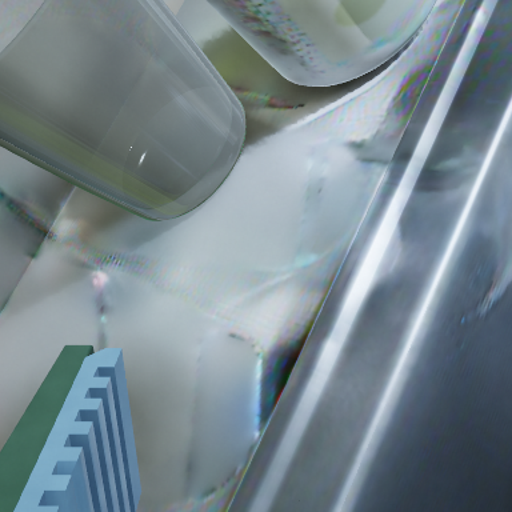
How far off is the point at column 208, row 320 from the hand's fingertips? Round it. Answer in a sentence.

The gap from the gripper tips to the point at column 208, row 320 is around 16 centimeters.

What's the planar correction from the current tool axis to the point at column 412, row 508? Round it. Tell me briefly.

The gripper should go 2 centimeters right and 10 centimeters down.

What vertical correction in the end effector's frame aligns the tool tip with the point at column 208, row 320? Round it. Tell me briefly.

It's 7 centimeters down.

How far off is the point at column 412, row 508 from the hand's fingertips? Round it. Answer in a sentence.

The gap from the gripper tips to the point at column 412, row 508 is around 12 centimeters.

